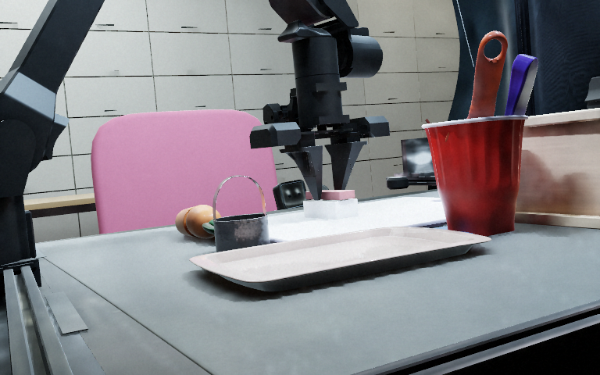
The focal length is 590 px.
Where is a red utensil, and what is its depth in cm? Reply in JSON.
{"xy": [482, 82], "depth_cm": 51.3}
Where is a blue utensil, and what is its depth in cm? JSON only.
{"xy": [525, 80], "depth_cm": 51.8}
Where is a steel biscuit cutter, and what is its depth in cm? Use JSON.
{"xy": [229, 236], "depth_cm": 56.8}
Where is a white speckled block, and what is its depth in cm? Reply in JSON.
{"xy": [350, 207], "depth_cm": 74.2}
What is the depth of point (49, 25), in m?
0.51
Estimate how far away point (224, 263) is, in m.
0.51
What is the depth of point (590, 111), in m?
0.53
